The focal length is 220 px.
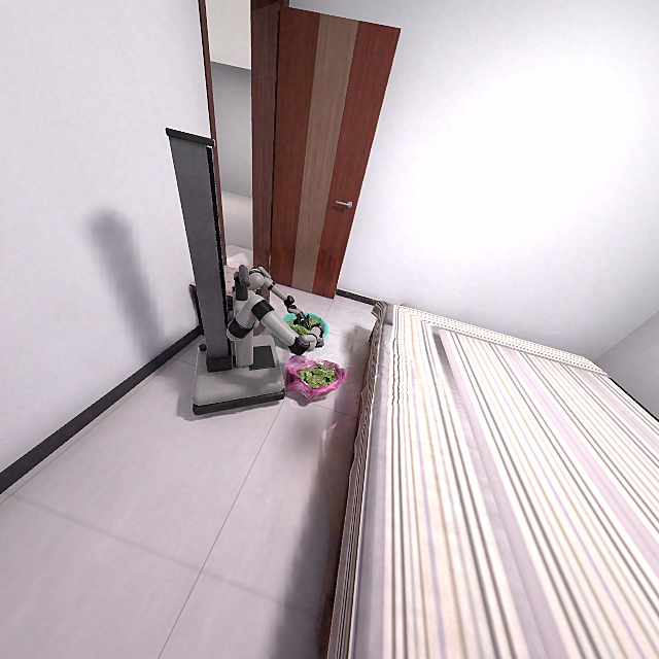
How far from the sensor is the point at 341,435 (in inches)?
50.64

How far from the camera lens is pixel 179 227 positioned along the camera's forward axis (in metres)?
1.264

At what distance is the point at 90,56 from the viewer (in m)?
0.737

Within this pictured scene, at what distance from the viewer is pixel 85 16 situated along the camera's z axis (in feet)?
2.308

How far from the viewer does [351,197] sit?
6.537 ft

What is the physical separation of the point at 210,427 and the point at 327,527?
0.750 meters

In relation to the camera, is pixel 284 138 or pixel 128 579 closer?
pixel 128 579

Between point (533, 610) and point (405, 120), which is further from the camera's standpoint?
point (405, 120)

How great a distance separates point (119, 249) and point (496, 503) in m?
1.786

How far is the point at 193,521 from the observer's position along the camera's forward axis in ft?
2.876

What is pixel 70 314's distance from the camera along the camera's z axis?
35.02 inches

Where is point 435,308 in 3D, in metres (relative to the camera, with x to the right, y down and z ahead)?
(1.228, -0.246, 2.538)

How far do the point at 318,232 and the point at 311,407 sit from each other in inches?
67.21

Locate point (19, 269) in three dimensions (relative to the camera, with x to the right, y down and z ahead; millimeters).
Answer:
(-1027, -199, 722)

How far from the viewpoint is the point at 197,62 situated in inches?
42.81

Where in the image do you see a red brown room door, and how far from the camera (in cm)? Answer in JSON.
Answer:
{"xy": [312, 187], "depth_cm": 202.5}

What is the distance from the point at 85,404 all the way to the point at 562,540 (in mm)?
1935

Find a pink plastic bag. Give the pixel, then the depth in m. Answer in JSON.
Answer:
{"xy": [295, 372], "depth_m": 1.403}

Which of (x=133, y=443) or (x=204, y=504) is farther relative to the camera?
(x=133, y=443)
